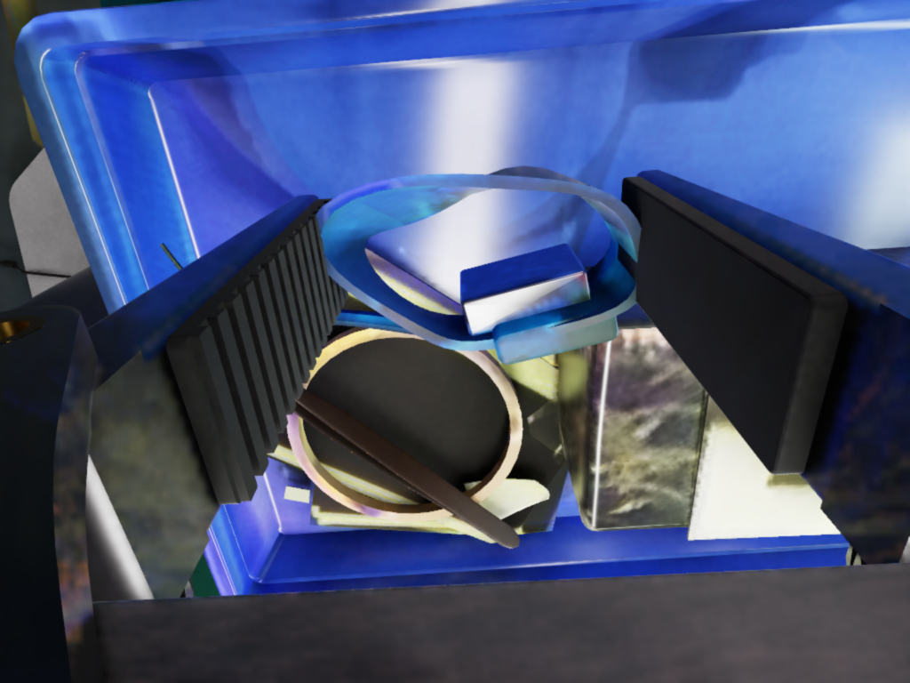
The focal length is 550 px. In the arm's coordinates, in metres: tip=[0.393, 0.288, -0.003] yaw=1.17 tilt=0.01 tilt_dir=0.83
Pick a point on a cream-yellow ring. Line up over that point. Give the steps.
Cream-yellow ring: pixel (401, 510)
Going straight down, the gripper lands at: (468, 176)
Gap right in the picture ≈ -0.034 m
Gap up in the picture ≈ -0.123 m
Picture right, in the arm's axes = (cos(yaw), sin(yaw)) = (cos(1.17), sin(1.17)) = (0.390, 0.921)
Picture up, in the arm's axes = (-sin(yaw), cos(yaw)) = (-0.921, 0.390)
Move = gap right × picture right + gap up × picture up = -0.034 × (0.390, 0.921) + (-0.123) × (-0.921, 0.390) = (0.100, -0.079) m
Target = tip + move = (0.393, 0.288) + (0.100, -0.079) = (0.493, 0.209) m
Length of the move = √(0.100² + (-0.079)²) = 0.127 m
Lined up already (within 0.02 m)? 0.127 ≥ 0.02, so no
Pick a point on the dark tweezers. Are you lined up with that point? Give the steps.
Dark tweezers: pixel (400, 469)
Going straight down, the gripper lands at: (468, 176)
Gap right in the picture ≈ -0.030 m
Gap up in the picture ≈ -0.094 m
Picture right, in the arm's axes = (cos(yaw), sin(yaw)) = (cos(1.17), sin(1.17)) = (0.390, 0.921)
Picture up, in the arm's axes = (-sin(yaw), cos(yaw)) = (-0.921, 0.390)
Move = gap right × picture right + gap up × picture up = -0.030 × (0.390, 0.921) + (-0.094) × (-0.921, 0.390) = (0.075, -0.064) m
Target = tip + move = (0.393, 0.288) + (0.075, -0.064) = (0.468, 0.224) m
Length of the move = √(0.075² + (-0.064)²) = 0.099 m
Lined up (within 0.02 m)? 0.099 ≥ 0.02, so no
